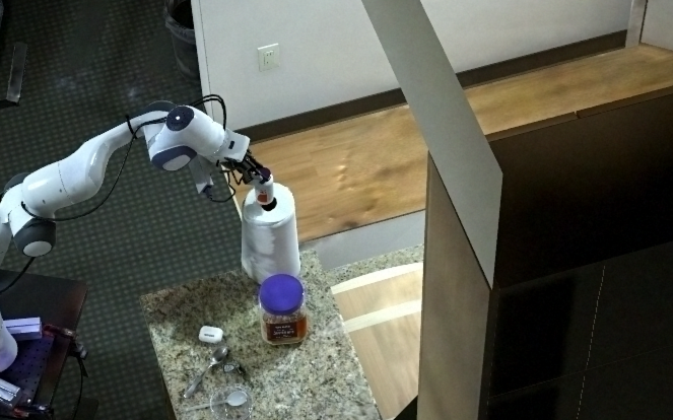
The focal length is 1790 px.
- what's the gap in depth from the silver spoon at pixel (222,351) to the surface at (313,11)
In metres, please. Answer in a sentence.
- The surface at (313,11) sits deeper in the scene than the silver spoon at pixel (222,351), by 1.21 metres.
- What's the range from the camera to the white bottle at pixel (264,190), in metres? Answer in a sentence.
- The white bottle at pixel (264,190) sits 4.51 metres from the camera.
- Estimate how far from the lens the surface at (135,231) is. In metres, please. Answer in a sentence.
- Looking through the camera, the surface at (135,231) is about 6.08 metres away.
